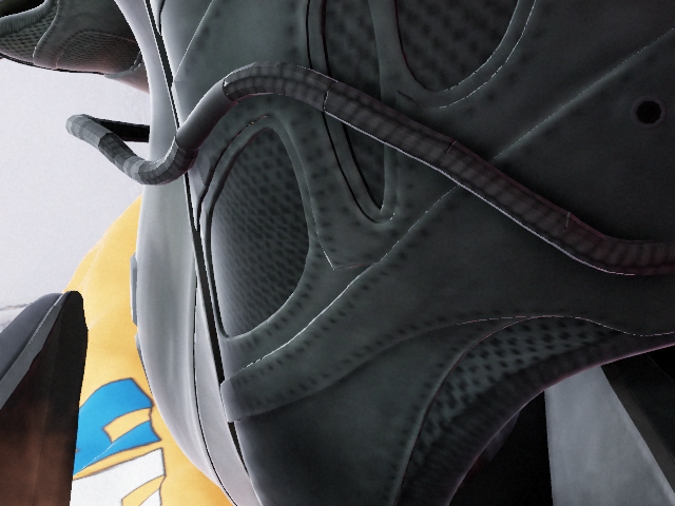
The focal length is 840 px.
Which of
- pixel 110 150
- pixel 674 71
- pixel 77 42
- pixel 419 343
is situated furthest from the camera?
pixel 77 42

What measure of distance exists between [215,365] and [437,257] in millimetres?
58

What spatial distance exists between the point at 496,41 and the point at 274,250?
0.140 feet

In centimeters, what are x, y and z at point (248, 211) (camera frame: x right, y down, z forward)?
(-1.3, -0.6, 12.0)

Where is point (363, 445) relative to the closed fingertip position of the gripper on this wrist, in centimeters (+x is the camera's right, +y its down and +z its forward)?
(0.9, 1.1, -2.0)

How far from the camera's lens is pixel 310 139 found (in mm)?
106

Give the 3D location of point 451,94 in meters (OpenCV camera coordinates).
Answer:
(0.013, -0.019, 0.098)

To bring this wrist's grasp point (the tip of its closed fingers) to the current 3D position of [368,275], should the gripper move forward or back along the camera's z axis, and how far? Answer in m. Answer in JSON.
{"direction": "back", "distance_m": 0.034}

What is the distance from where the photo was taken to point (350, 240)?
110 mm

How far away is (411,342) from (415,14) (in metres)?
0.043

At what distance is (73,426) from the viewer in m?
0.134

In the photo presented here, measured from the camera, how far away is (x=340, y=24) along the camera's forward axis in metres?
0.100

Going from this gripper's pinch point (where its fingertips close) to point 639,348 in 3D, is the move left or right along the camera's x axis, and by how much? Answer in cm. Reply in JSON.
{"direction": "right", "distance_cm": 4.2}

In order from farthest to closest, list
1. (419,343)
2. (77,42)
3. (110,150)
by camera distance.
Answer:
(77,42)
(110,150)
(419,343)

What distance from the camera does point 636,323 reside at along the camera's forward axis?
0.329 feet

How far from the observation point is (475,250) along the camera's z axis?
0.339 ft

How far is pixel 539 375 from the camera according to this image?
0.360 ft

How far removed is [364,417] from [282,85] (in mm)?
50

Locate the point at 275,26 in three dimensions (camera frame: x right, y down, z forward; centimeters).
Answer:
(-0.8, -2.7, 10.2)

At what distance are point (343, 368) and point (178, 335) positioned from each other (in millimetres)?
60

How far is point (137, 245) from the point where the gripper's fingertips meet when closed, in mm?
56

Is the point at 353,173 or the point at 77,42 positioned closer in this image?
the point at 353,173

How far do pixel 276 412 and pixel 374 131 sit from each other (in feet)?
0.180

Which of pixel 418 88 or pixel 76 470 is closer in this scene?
pixel 418 88

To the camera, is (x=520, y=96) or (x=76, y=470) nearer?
(x=520, y=96)

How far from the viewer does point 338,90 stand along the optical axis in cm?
9.8

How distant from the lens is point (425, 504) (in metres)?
0.124
